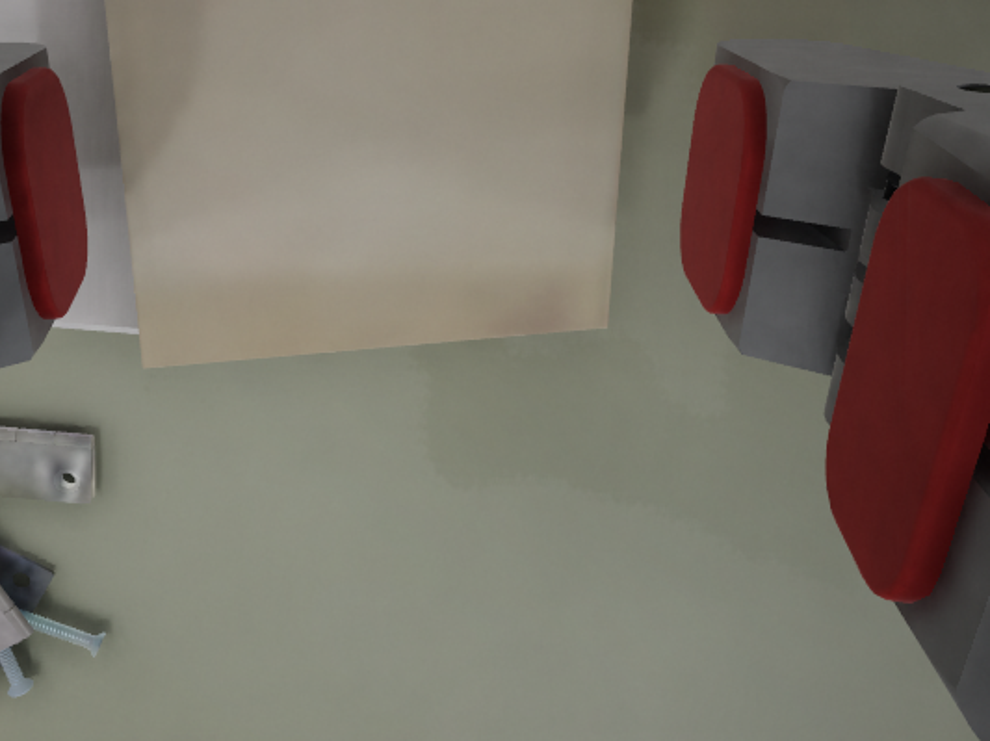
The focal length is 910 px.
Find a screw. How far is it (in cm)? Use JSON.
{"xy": [54, 628], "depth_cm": 24.2}
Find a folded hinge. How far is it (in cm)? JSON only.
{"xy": [52, 454], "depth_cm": 22.7}
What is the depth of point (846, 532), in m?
0.08
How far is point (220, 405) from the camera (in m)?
0.23
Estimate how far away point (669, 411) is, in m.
0.23
